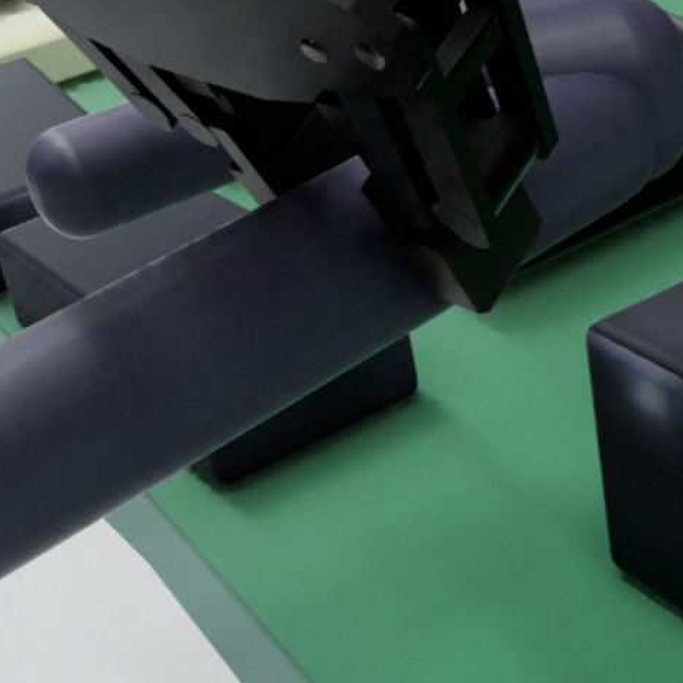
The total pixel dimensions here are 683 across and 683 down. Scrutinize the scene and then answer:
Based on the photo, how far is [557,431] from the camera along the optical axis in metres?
0.47

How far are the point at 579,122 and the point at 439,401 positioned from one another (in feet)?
0.69

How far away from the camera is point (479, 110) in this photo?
9.61 inches

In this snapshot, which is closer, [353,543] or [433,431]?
[353,543]

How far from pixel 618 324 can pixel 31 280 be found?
8.59 inches

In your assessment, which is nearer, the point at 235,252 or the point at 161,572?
the point at 235,252

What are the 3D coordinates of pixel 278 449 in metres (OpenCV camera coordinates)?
(-0.016, 0.028, 0.471)

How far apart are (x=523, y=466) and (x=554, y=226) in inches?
6.96

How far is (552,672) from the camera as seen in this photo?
15.16 inches

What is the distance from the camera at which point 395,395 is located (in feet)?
1.60

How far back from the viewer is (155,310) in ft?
0.80

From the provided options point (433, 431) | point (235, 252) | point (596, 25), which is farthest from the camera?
point (433, 431)

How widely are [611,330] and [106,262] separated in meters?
0.19

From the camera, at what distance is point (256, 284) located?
9.88 inches

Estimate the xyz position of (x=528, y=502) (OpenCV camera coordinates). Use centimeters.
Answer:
(4.5, 3.9, 44.1)

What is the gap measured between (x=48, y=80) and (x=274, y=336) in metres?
0.45

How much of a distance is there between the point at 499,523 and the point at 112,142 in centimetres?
15.6

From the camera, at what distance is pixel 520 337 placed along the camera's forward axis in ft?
1.68

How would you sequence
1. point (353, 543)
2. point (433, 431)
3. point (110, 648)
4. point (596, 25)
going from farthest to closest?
point (433, 431)
point (353, 543)
point (110, 648)
point (596, 25)

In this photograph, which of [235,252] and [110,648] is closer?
[235,252]

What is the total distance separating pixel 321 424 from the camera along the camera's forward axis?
0.48 m

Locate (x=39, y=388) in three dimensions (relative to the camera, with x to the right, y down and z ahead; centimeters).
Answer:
(-3.8, 0.6, 23.3)

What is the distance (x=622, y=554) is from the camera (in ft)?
1.32
